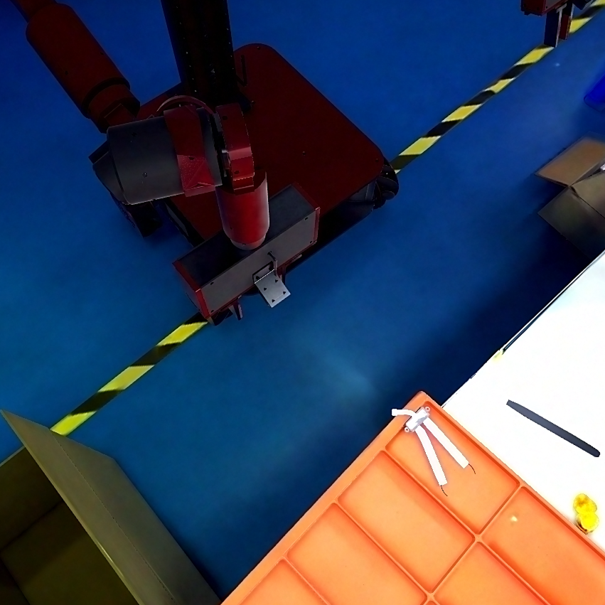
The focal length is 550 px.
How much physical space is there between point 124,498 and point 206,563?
1.025 feet

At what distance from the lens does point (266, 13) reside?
87.20 inches

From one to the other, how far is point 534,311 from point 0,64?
2.10 m

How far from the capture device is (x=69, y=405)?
1.58 m

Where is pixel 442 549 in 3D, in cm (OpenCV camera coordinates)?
(18.9, 33.3, 73.8)

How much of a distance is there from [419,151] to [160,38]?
108.7 centimetres

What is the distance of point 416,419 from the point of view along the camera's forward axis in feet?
2.61

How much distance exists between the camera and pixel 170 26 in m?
1.30

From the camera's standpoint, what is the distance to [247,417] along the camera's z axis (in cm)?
157.1

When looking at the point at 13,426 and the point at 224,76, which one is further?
the point at 224,76

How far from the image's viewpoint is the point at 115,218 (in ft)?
6.02

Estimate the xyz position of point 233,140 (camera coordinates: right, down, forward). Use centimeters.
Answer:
(-5.2, -12.1, 41.8)

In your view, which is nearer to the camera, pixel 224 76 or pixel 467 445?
pixel 467 445

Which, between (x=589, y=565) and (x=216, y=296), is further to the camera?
(x=589, y=565)

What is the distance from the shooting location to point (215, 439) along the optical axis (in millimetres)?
1545

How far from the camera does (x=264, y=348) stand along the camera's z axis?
65.20 inches

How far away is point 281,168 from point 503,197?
81.5 cm
